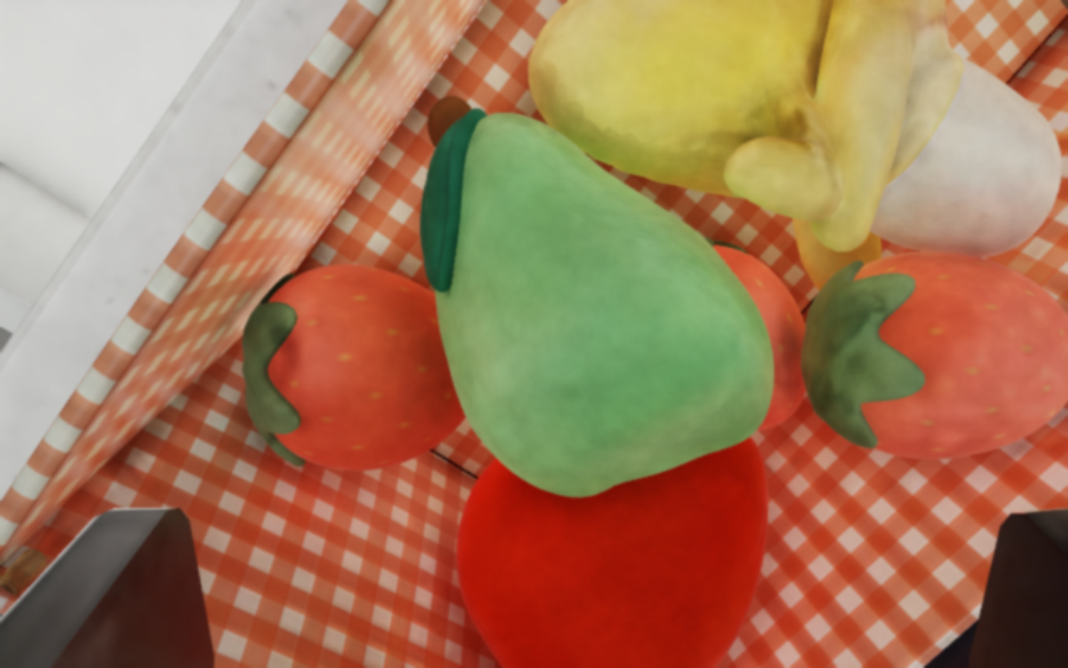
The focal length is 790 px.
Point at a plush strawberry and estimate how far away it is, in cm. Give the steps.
Location: (340, 343)
Edges: (319, 267), (371, 470)
Size in pixels = sqrt((371 - 319)**2 + (470 - 267)**2) = 210 px
Real size ~ 4.9 cm
Distance from the camera = focal length * real size / size in pixels = 790 * 4.9 / 210 = 18.4 cm
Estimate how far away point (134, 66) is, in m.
0.337
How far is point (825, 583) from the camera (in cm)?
20.1
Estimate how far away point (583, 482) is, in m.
0.147
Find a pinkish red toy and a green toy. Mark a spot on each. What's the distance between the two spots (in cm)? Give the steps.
Pinkish red toy: at (969, 368), depth ~ 15.4 cm
Green toy: at (511, 221), depth ~ 13.9 cm
Offset across the image ~ 9.3 cm
Depth offset = 15.4 - 13.9 = 1.5 cm
Total distance = sqrt(offset across the image**2 + depth offset**2) = sqrt(9.3**2 + 1.5**2) = 9.4 cm
